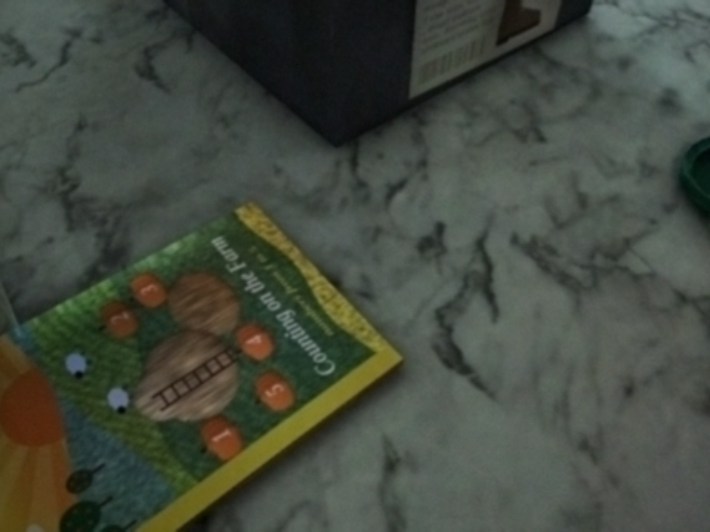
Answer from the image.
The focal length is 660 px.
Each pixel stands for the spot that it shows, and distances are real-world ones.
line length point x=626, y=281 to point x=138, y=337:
264 millimeters
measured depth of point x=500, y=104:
457 millimeters
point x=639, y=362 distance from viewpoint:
337 millimeters
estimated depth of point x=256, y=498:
287 millimeters
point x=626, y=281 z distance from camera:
368 millimeters
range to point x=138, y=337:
321 millimeters
